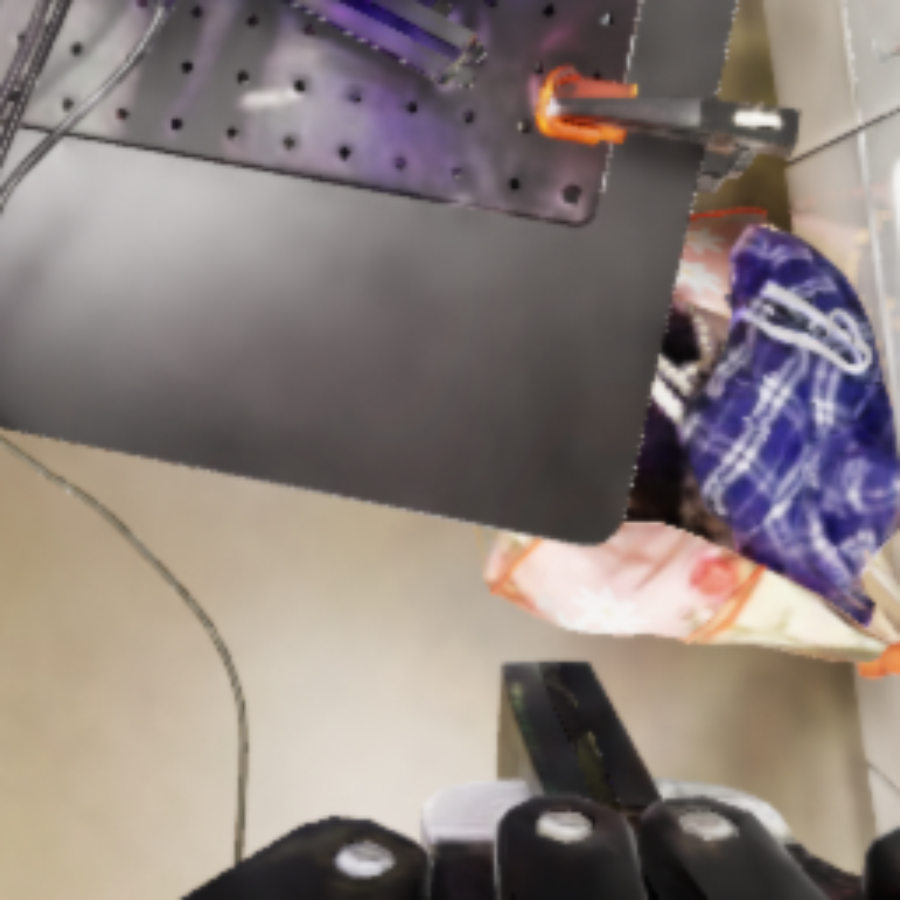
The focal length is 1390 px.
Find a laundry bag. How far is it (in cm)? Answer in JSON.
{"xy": [614, 600], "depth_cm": 142.2}
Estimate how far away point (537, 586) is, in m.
1.484
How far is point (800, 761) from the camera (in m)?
1.673
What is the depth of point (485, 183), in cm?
61.1
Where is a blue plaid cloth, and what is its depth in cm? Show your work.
Position in the image: (758, 432)
Edges: (700, 390), (896, 451)
Size in the image = √((896 - 700)² + (451 - 390)²) = 205 px
Real size ≈ 18.8 cm
Distance = focal length × real size / size in the image = 1390 × 18.8 / 205 = 127.5 cm
